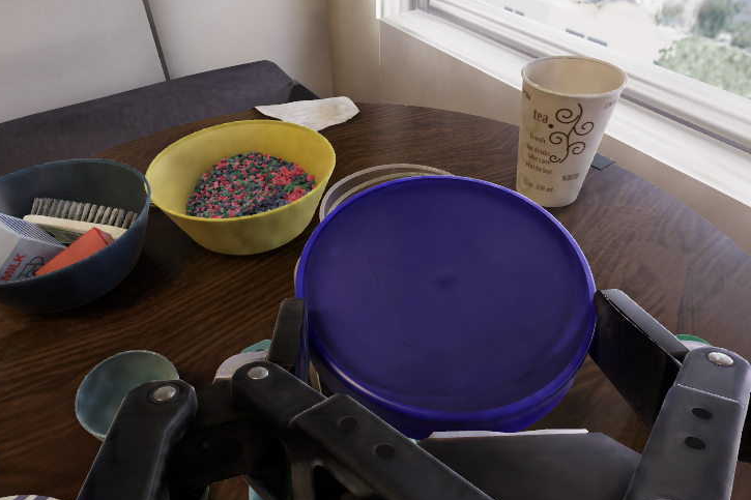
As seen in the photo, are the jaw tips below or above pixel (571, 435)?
above
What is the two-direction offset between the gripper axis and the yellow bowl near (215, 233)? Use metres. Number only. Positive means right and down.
-0.140, 0.068
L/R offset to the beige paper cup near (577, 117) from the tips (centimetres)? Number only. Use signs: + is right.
16.7
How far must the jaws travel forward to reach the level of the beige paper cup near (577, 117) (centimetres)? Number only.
31.1
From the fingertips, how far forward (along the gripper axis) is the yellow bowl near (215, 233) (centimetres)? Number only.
27.4
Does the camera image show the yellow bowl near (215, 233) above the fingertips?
yes
